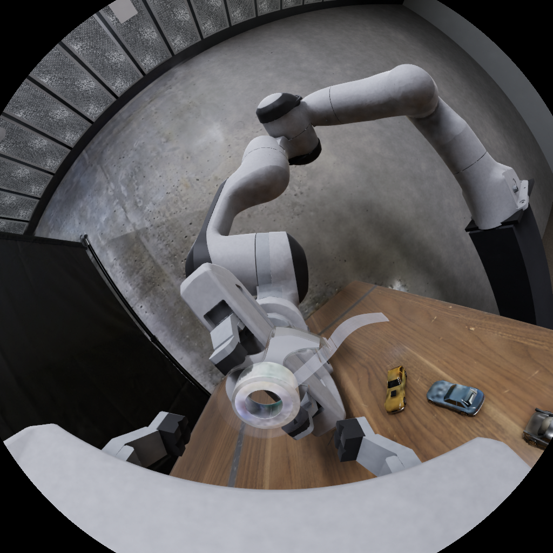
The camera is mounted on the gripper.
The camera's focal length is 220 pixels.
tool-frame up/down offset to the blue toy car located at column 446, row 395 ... 46 millimeters down
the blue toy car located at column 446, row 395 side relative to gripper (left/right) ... Right
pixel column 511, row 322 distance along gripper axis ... 58 millimeters
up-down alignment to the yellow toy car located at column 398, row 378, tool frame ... 59 millimeters down
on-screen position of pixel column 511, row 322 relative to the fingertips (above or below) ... Above
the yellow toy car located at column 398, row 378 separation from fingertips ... 223 millimeters
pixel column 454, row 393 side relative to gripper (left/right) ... Right
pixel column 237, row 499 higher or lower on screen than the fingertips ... Lower
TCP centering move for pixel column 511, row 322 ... 292 millimeters to the right and 22 millimeters up
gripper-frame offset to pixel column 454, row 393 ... 186 millimeters to the right, 39 millimeters down and 49 millimeters forward
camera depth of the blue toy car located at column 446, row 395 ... 157 millimeters
